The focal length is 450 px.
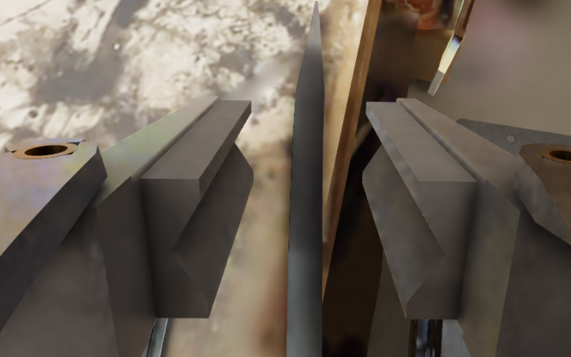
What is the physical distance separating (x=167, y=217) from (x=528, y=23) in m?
1.169

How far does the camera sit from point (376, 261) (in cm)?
59.6

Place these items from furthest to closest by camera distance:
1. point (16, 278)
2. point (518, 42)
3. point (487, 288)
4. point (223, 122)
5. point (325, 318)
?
point (518, 42) → point (325, 318) → point (223, 122) → point (487, 288) → point (16, 278)

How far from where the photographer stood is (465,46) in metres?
0.991

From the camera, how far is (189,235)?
6.9 cm

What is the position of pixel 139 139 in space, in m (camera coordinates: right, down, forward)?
(-0.023, -0.006, 0.072)

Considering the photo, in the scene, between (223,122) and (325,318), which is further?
(325,318)

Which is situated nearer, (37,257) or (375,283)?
(37,257)

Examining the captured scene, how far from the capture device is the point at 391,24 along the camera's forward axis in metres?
0.738

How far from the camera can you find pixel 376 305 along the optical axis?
2.661 feet

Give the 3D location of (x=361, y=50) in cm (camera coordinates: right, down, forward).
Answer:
(8.4, -14.3, 49.2)

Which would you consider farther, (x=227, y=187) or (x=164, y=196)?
(x=227, y=187)

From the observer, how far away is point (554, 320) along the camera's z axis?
0.048 metres

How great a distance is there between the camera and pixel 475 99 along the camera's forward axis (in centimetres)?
94.4

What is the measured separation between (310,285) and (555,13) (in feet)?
3.840

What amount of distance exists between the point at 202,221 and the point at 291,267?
51mm

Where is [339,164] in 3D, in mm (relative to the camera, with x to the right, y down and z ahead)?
(55, -14, 446)

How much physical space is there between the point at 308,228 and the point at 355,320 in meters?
0.491

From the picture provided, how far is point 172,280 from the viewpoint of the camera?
63 millimetres

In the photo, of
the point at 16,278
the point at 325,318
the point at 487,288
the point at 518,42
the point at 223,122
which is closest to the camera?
the point at 16,278

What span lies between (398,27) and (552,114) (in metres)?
0.444

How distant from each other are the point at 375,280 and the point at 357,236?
0.204 ft

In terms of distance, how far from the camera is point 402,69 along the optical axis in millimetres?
700
